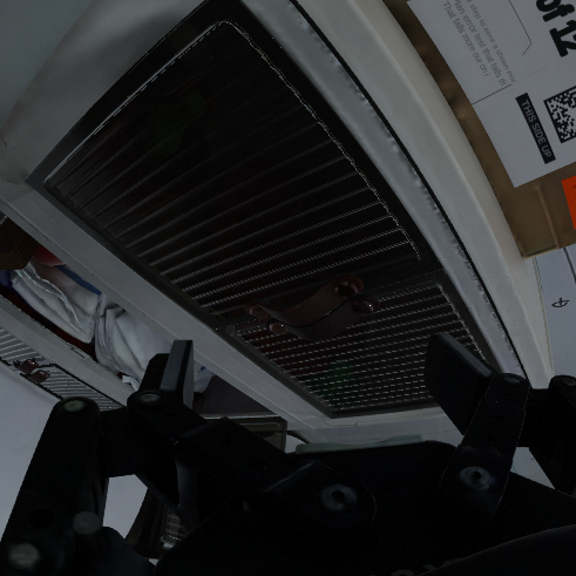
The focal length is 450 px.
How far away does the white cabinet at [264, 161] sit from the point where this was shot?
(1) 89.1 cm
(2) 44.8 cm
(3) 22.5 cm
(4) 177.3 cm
(3)
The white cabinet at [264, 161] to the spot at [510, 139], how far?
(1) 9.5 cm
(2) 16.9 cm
(2)
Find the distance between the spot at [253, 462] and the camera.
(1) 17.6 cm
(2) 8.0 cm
(2)
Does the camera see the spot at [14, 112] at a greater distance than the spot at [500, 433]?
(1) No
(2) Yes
(2)
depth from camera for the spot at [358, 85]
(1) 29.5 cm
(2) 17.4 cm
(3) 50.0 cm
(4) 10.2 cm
(2)
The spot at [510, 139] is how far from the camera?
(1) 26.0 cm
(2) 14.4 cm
(1)
